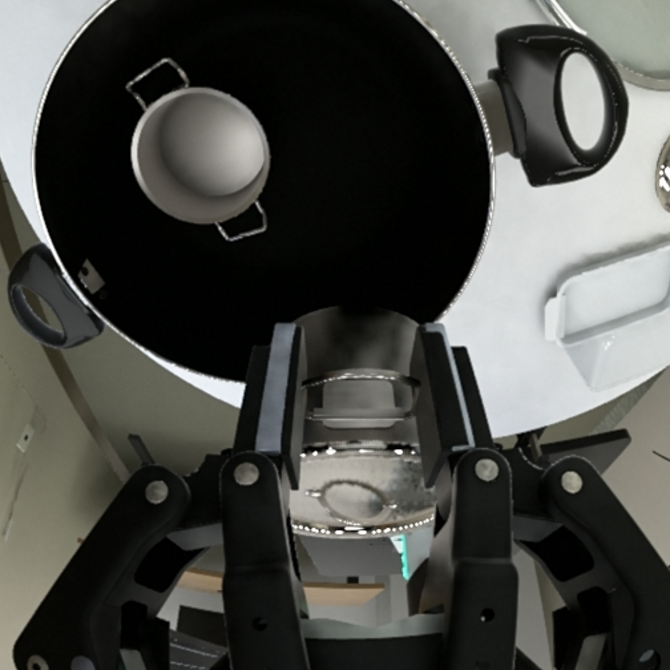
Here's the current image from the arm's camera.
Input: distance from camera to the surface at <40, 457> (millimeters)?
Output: roughly 1391 mm
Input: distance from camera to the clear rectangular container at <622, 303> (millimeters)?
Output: roughly 253 mm
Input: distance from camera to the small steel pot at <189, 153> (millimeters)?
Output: roughly 236 mm
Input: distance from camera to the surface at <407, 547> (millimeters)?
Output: roughly 586 mm
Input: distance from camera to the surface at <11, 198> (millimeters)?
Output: roughly 1006 mm
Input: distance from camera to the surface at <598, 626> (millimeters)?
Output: roughly 55 mm
